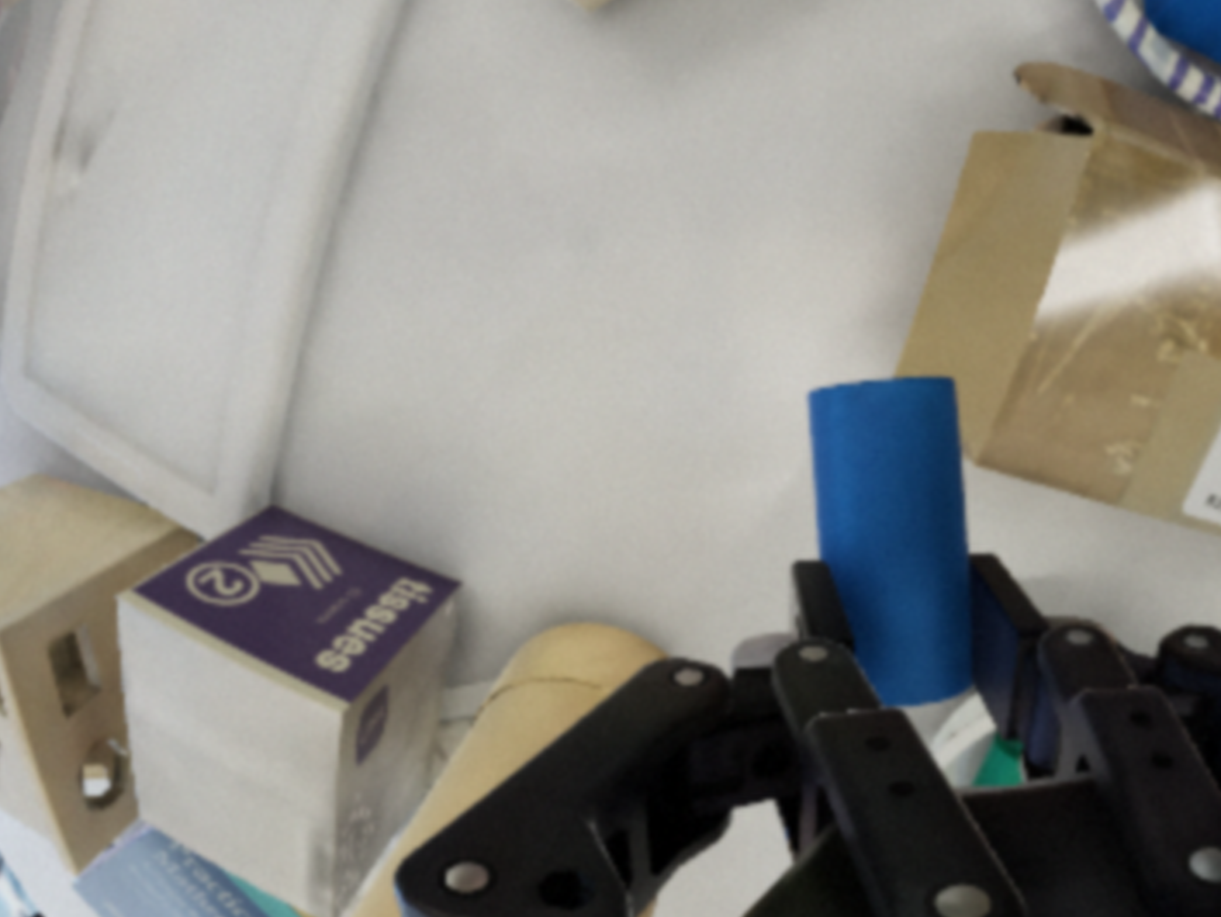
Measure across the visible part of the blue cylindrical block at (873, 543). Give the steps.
Actual size ≈ 2.9 cm
Edges: (817, 548), (968, 537)
Size in the image = √((968 − 817)² + (548 − 537)²) = 151 px
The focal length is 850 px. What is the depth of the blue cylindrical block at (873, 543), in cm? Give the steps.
Depth = focal length × actual size / size in the image = 850 × 2.9 / 151 = 16.3 cm
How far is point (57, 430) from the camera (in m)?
0.367
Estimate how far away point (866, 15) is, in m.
0.295
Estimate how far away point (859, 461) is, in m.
0.152
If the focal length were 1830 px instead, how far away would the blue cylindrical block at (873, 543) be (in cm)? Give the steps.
Depth = focal length × actual size / size in the image = 1830 × 2.9 / 151 = 35.1 cm
